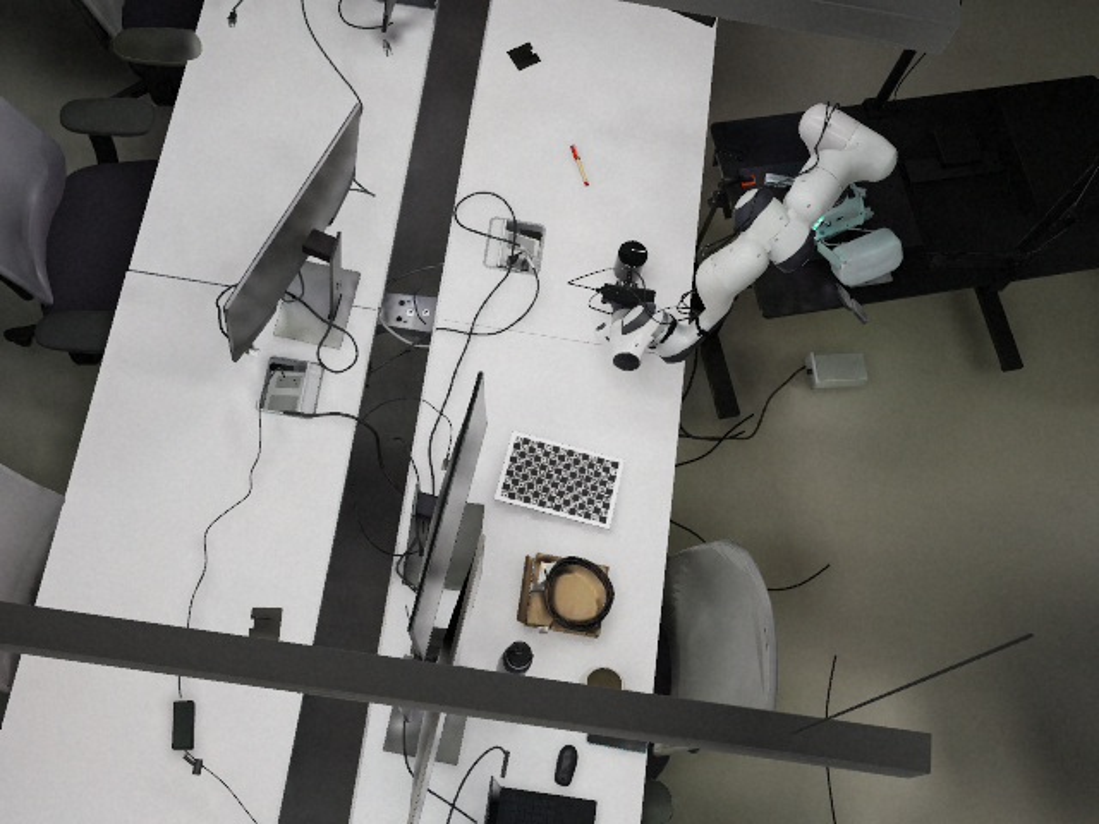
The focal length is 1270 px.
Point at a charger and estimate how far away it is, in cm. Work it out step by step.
Pixel: (186, 730)
Edge pixels: (183, 700), (183, 750)
Size in the image = 750 − 700 = 50 px
Real size ≈ 11.3 cm
Depth = focal length × real size ÷ size in the image = 1270 × 11.3 ÷ 50 = 287.0 cm
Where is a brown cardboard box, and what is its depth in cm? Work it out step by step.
Pixel: (579, 593)
Edge pixels: (555, 573), (596, 614)
Size in the image = √((596 − 555)² + (614 − 573)²) = 58 px
Real size ≈ 14.2 cm
Depth = focal length × real size ÷ size in the image = 1270 × 14.2 ÷ 58 = 310.9 cm
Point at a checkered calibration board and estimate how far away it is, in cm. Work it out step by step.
Pixel: (565, 472)
Edge pixels: (503, 465), (616, 494)
Size in the image = √((616 − 503)² + (494 − 465)²) = 117 px
Real size ≈ 30.0 cm
Depth = focal length × real size ÷ size in the image = 1270 × 30.0 ÷ 117 = 325.6 cm
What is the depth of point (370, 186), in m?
3.533
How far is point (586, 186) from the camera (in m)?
3.599
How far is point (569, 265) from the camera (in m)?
3.509
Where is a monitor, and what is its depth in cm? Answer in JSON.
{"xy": [279, 273], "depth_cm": 299.5}
